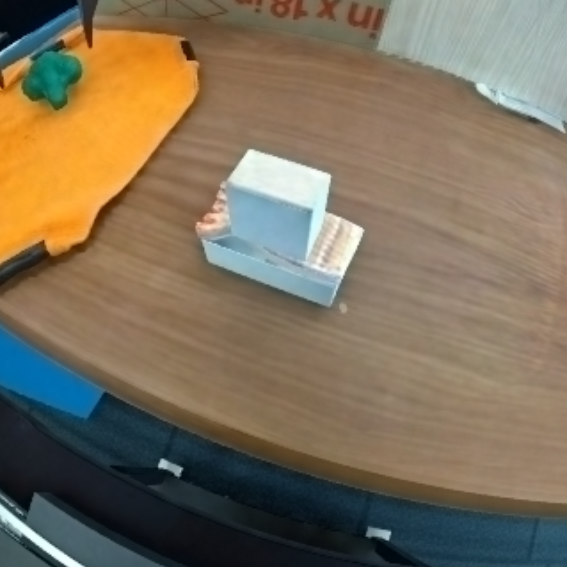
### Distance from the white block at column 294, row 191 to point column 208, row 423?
~106 mm

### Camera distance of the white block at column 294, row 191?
~138 mm

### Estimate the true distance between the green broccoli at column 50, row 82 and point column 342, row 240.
~270 mm

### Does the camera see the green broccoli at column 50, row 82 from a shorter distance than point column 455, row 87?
yes

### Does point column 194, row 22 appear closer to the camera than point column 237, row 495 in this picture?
yes

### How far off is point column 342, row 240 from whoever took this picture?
~169 mm

